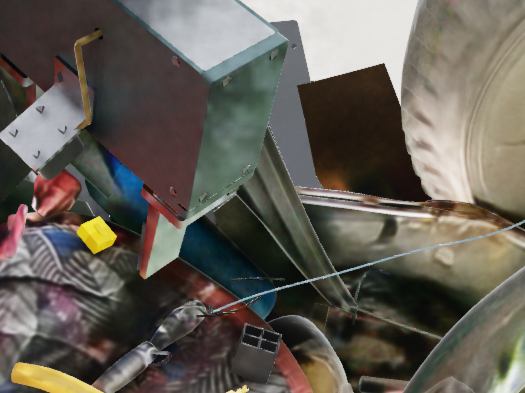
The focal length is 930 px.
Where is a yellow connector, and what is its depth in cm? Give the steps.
Location: (95, 228)
Opposite edges: (86, 222), (106, 247)
Span in pixels = sqrt((106 - 86)^2 + (247 - 222)^2) = 32 px
Physical span: about 2.5 cm
Depth = focal length * physical span / span in pixels = 930 * 2.5 / 32 = 72.7 cm
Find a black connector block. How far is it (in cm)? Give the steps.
Location: (263, 351)
Opposite edges: (248, 377), (263, 329)
Span in pixels = sqrt((263 - 248)^2 + (377 - 329)^2) = 50 px
Physical span: about 3.7 cm
Depth = focal length * physical span / span in pixels = 930 * 3.7 / 50 = 68.8 cm
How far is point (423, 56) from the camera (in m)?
0.83
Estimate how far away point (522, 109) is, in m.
0.81
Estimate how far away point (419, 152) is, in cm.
93.2
